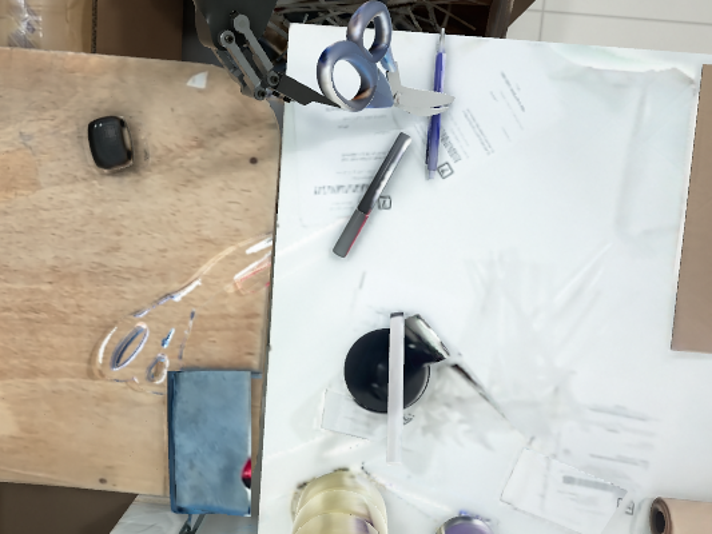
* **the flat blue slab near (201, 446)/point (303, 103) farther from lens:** The flat blue slab near (201, 446)
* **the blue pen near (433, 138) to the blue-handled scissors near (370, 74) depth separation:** 0.15 metres
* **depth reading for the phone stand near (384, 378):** 0.73 metres
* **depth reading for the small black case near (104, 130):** 0.69 metres
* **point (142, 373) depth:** 0.74 metres
